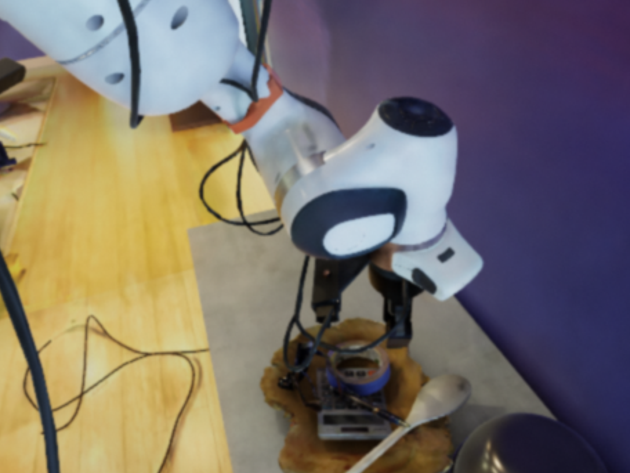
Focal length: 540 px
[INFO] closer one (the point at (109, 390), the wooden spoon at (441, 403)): wooden spoon at (441, 403)
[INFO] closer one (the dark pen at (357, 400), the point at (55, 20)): point at (55, 20)
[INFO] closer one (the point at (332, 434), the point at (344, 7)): point at (332, 434)
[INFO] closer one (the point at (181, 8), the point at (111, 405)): point at (181, 8)
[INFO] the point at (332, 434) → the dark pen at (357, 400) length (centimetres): 6.1
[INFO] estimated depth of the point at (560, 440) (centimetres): 63.1
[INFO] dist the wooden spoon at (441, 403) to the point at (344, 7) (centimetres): 82.8
